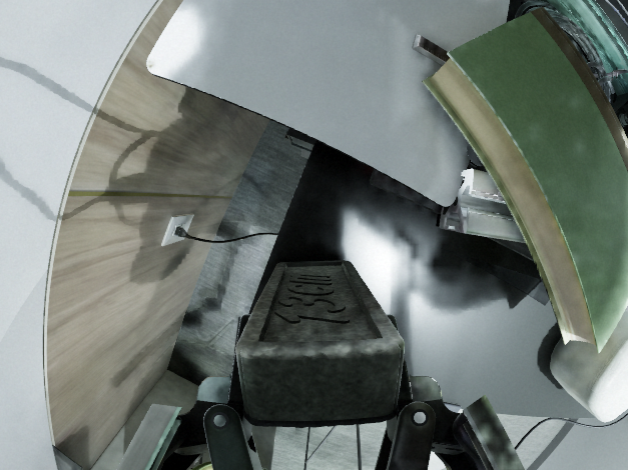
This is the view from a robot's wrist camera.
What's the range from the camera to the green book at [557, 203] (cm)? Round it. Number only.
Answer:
12
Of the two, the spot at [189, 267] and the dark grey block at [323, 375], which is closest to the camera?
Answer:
dark grey block at [323, 375]
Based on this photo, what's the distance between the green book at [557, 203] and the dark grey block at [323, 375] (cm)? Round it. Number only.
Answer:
15
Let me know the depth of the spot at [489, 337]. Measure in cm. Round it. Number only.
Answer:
22
